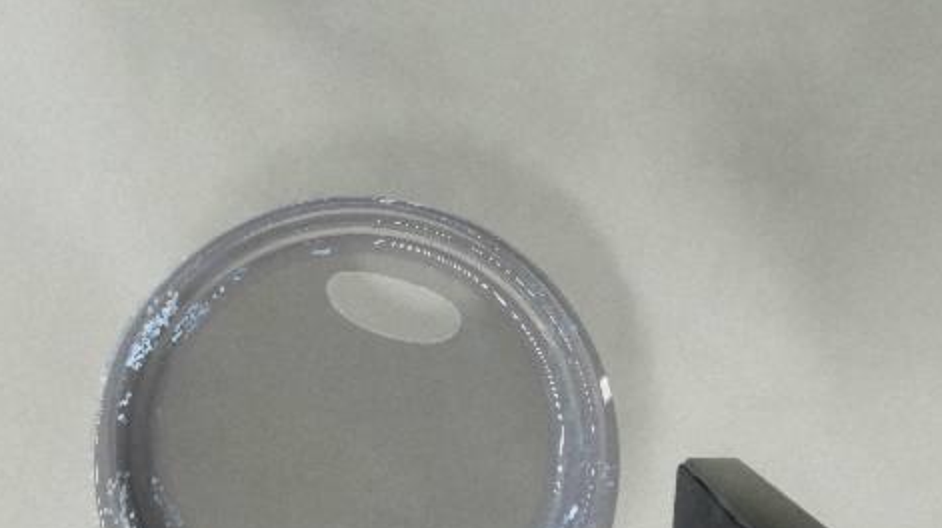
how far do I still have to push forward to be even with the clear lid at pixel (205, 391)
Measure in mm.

Looks like 31 millimeters.

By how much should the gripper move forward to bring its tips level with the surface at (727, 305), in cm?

Approximately 3.8 centimeters.

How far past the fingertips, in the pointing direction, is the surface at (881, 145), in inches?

Approximately 1.5 inches.

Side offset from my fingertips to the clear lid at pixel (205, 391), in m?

Something like 0.015 meters left.

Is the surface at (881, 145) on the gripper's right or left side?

Should be right.

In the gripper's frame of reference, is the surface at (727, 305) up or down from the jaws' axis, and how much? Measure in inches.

Shift 0.8 inches up.

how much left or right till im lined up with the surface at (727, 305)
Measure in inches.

Estimate: 2.6 inches right.

